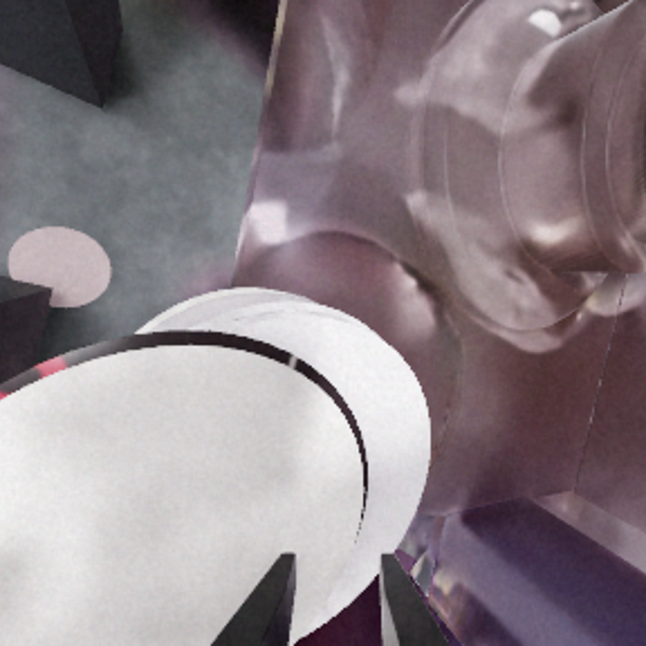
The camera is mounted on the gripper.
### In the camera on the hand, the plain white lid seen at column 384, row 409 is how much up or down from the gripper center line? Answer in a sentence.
To line the gripper up with the plain white lid seen at column 384, row 409 in its own frame, it must move 2.6cm up.

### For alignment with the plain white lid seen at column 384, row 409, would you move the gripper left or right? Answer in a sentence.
With respect to the fingers, the plain white lid seen at column 384, row 409 is located on the right.

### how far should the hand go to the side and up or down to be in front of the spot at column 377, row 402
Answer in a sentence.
Pointing the fingers straight at the spot at column 377, row 402 calls for a shift of 1.4cm to the right and 3.0cm up.

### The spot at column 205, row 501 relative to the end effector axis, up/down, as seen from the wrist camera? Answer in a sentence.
Seen from the wrist camera, the spot at column 205, row 501 sits off the gripper axis vertically, at 1.3cm up.

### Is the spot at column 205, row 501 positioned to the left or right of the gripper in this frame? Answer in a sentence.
To center on the spot at column 205, row 501, the arm must translate left.

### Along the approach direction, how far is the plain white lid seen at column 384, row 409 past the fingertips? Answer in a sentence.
The approach depth from the fingertips to the plain white lid seen at column 384, row 409 is about 5.2cm.

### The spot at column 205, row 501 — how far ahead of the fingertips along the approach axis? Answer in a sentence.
Only counting the approach direction, the spot at column 205, row 501 is forward of the fingertip plane by 1.2cm.

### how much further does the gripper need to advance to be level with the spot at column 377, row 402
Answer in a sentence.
Along the tool axis, the spot at column 377, row 402 sits beyond the tool tip by 5.1cm.

